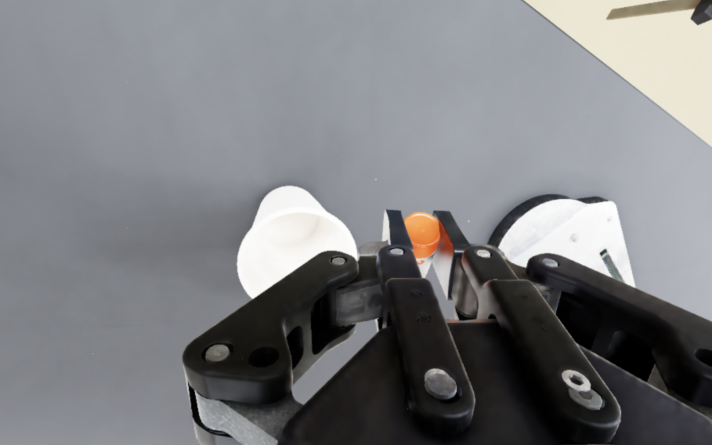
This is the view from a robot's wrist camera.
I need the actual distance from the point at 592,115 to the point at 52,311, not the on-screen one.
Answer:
It comes to 0.582 meters.
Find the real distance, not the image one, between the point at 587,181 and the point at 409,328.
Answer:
Somewhere around 0.456 meters.
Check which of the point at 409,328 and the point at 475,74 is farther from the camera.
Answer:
the point at 475,74
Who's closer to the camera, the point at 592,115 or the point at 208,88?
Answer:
The point at 208,88 is nearer the lens.
